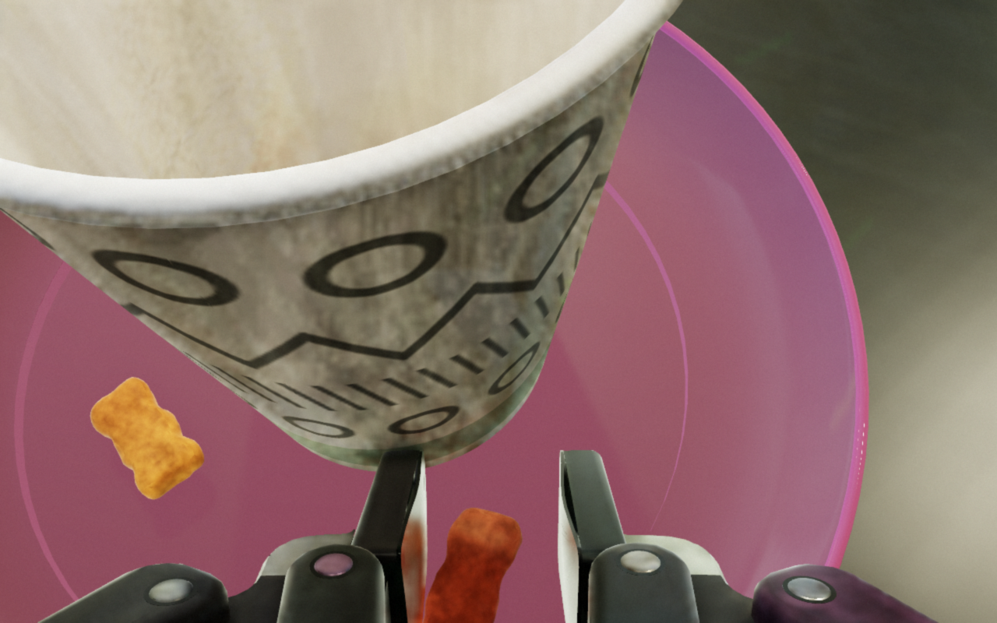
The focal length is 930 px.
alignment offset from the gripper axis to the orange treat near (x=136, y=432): Left: 0.064m, then up: 0.009m.
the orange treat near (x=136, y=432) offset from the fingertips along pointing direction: 0.012m.
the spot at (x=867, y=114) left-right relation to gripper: Right.
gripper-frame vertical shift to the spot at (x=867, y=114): Up: 0.064m.
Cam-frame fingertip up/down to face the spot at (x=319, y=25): Up.
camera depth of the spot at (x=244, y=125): 0.162m.
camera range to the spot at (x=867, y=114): 0.210m.
